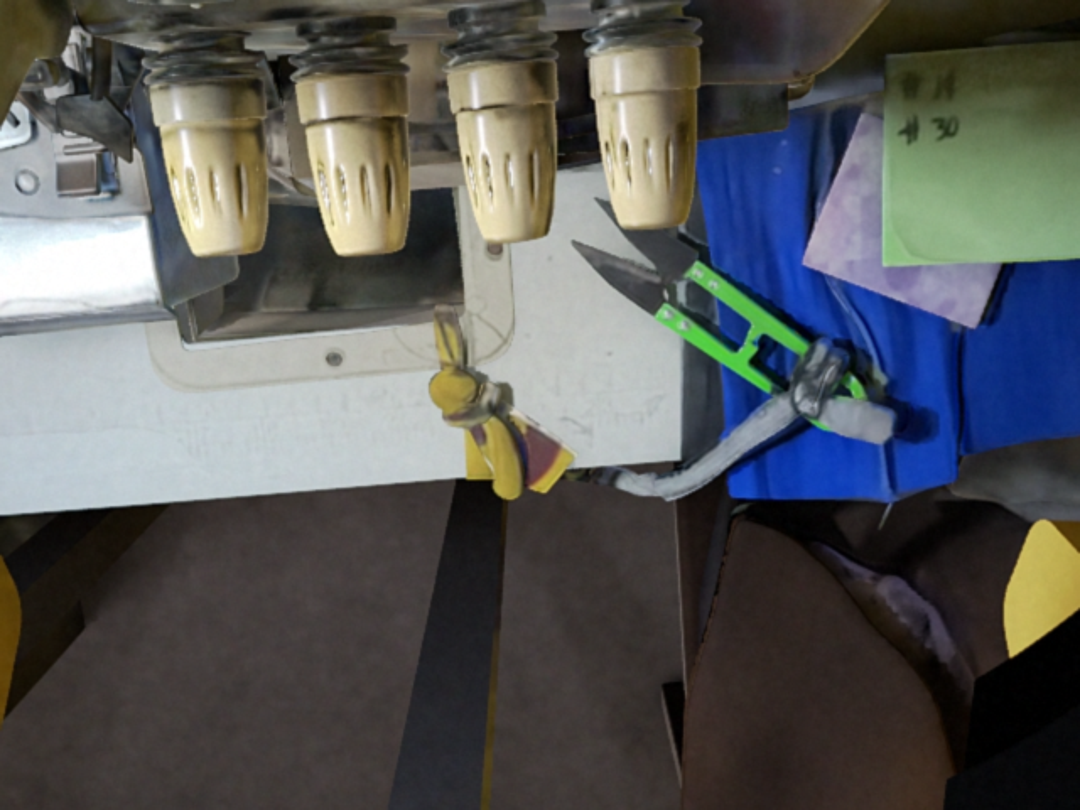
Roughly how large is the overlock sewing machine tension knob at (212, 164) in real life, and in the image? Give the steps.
Physical span: about 3.4 cm
Opposite edges: (206, 79), (219, 256)
Span in pixels = sqrt((219 - 206)^2 + (256 - 79)^2) = 177 px
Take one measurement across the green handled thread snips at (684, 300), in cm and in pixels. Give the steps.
Physical span: about 2.5 cm
Opposite edges: (668, 327), (707, 266)
Span in pixels = sqrt((707 - 668)^2 + (327 - 266)^2) = 72 px
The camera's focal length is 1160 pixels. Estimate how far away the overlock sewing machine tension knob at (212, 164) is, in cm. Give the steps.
Distance = focal length * physical span / span in pixels = 1160 * 3.4 / 177 = 22.3 cm
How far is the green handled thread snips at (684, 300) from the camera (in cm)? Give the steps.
Distance = focal length * physical span / span in pixels = 1160 * 2.5 / 72 = 40.3 cm
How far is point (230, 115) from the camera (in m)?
0.22
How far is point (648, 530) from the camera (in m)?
1.22
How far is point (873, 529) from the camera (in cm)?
63.1
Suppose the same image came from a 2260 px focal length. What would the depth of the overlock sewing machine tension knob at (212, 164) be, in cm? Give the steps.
Distance = focal length * physical span / span in pixels = 2260 * 3.4 / 177 = 43.4 cm
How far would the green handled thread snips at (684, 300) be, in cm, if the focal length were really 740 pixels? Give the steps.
Distance = focal length * physical span / span in pixels = 740 * 2.5 / 72 = 25.7 cm
